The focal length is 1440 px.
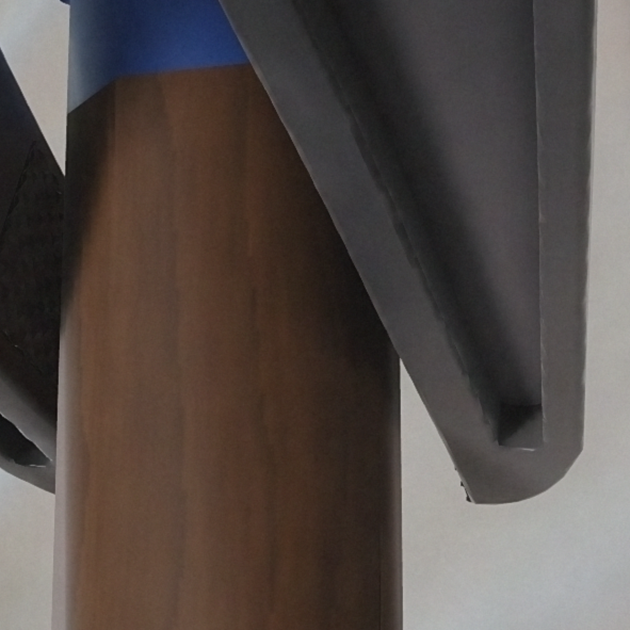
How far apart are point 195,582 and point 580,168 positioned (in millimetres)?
30

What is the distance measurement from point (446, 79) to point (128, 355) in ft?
0.09

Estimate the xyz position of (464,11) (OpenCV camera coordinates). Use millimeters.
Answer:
(6, -12, 58)

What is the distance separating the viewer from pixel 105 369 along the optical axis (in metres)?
0.08

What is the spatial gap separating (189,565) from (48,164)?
2.9 cm

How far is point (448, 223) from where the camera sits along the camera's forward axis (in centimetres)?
7.1

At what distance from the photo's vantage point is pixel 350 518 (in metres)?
0.08

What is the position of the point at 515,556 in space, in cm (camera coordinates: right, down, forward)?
(2.7, 3.3, 20.0)

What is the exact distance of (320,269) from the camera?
7.9 centimetres

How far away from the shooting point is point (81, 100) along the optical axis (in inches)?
3.37

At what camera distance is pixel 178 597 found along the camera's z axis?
0.07 meters

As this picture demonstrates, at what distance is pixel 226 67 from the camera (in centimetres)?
8.0

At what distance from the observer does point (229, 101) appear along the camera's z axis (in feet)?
0.26

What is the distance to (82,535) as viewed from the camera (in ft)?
0.26

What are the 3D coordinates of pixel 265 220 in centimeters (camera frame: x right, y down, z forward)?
(-0.3, -0.5, 7.8)
